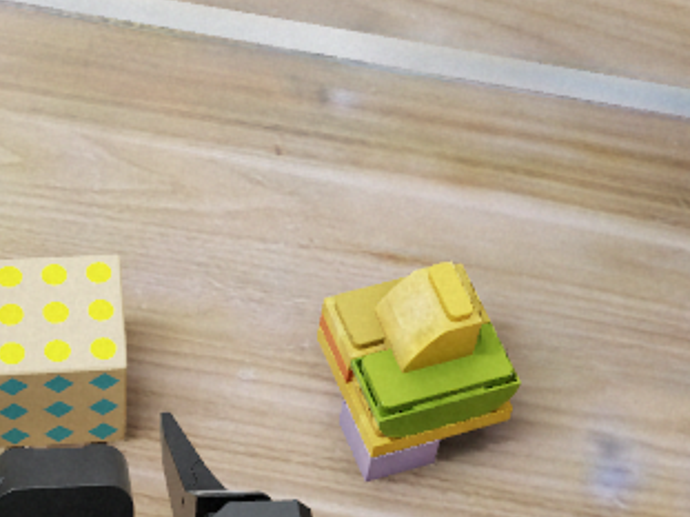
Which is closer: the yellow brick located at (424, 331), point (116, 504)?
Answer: Point (116, 504)
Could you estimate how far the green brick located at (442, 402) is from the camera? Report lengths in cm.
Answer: About 92.8 centimeters
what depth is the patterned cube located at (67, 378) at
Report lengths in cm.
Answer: About 91.3 centimeters
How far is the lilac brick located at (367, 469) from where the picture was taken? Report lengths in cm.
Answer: About 95.1 centimeters
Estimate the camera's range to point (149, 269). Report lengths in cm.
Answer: About 101.2 centimeters
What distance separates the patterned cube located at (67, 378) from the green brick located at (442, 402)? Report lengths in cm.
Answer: About 15.3 centimeters
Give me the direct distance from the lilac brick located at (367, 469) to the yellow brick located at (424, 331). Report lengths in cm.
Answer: About 7.1 centimeters
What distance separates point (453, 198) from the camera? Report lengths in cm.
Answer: About 105.5 centimeters
